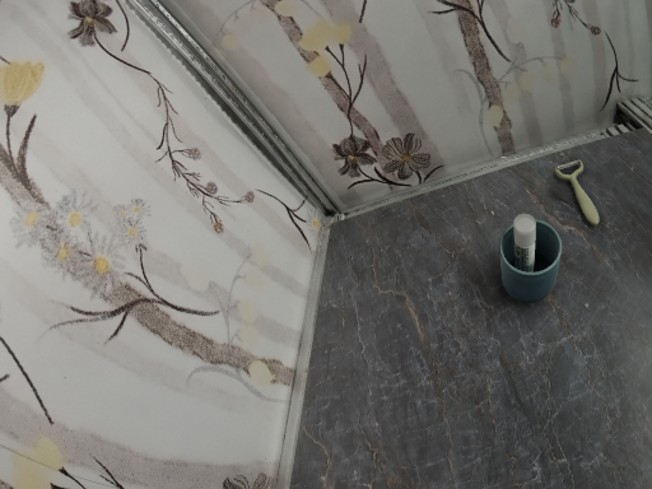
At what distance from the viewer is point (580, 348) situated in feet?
0.683

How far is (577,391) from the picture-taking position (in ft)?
0.605

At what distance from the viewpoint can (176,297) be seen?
1.042 ft

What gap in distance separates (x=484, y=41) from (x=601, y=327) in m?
0.451

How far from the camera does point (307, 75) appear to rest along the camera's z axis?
1.411 ft

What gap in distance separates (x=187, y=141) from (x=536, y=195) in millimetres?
553

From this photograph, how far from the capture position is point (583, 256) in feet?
0.845

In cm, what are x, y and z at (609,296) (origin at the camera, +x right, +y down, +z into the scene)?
(33.8, 6.1, 21.1)

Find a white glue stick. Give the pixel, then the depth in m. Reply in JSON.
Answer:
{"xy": [526, 259], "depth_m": 0.264}

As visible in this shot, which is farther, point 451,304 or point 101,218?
point 451,304

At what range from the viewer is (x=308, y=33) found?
368 millimetres

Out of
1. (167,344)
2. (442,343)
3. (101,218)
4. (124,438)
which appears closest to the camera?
(124,438)

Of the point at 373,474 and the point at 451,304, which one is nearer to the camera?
the point at 373,474

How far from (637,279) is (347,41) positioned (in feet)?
1.771

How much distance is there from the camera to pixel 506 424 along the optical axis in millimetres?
214

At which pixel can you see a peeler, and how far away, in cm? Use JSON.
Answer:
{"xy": [586, 209], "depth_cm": 27.4}

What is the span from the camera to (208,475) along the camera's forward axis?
252mm

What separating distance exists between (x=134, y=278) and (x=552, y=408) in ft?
1.595

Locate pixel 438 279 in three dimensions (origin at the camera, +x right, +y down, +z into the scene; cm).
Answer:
(15.9, 4.9, 37.5)
